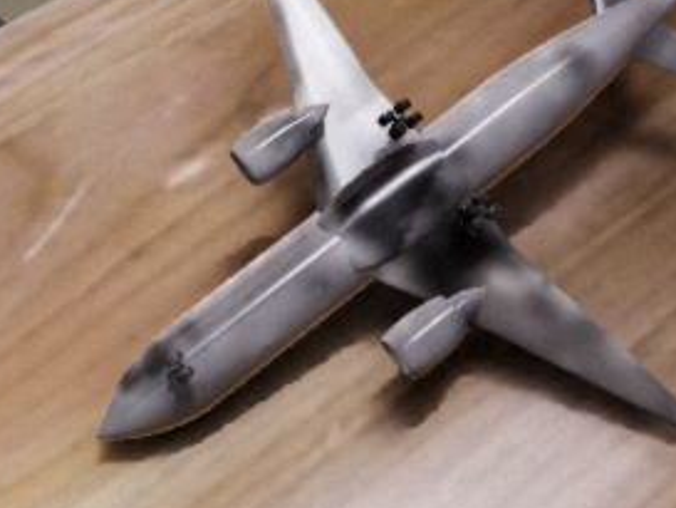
Input: distance camera the grey toy plane at pixel 397,234
1) 19.4 cm 2) 76.7 cm 3) 9.8 cm 4) 38.6 cm
Output: 1) 19.4 cm
Input: In three-dimensional space, how far apart are the grey toy plane at pixel 397,234 and the spot at pixel 650,392?
1) 3.0 cm 2) 5.2 cm
Output: 2) 5.2 cm
Input: Tell me the distance between the camera and the spot at pixel 464,142.
1) 61.0 cm 2) 106.8 cm 3) 34.8 cm 4) 19.9 cm
Output: 4) 19.9 cm
Input: how far the spot at pixel 464,142 from the spot at pixel 276,142
1) 3.4 cm 2) 6.8 cm
Output: 1) 3.4 cm
